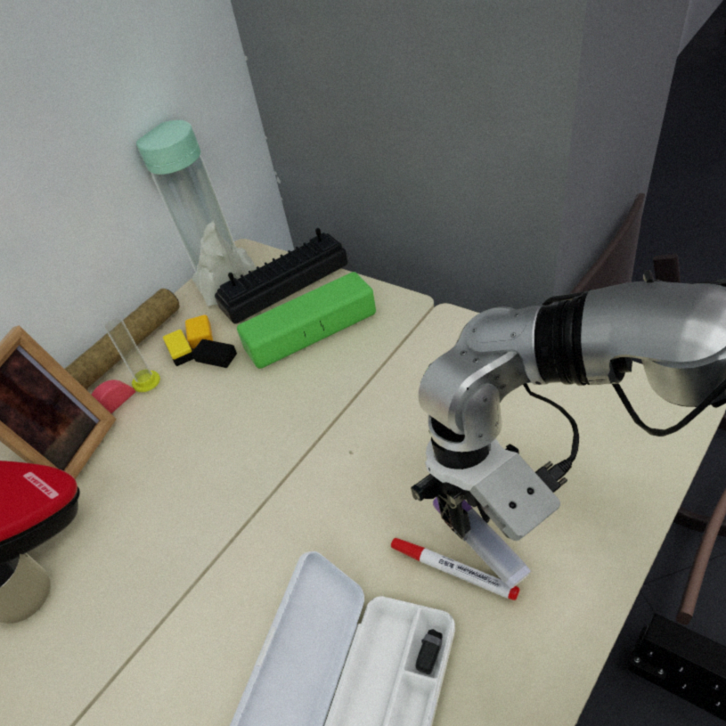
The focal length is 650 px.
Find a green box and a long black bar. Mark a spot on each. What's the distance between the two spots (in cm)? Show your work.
Green box: pixel (287, 321), depth ~ 87.7 cm
Long black bar: pixel (308, 270), depth ~ 97.0 cm
Offset in the image plane ~ 9.7 cm
Depth offset = 97.0 - 87.7 = 9.3 cm
Distance = sqrt(offset in the image plane**2 + depth offset**2) = sqrt(9.7**2 + 9.3**2) = 13.4 cm
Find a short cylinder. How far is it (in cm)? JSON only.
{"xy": [21, 598], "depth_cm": 68.3}
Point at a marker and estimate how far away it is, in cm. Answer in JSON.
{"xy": [486, 538], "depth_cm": 63.3}
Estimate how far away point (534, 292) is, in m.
0.978
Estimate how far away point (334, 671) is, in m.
0.603
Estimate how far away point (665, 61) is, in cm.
97.6
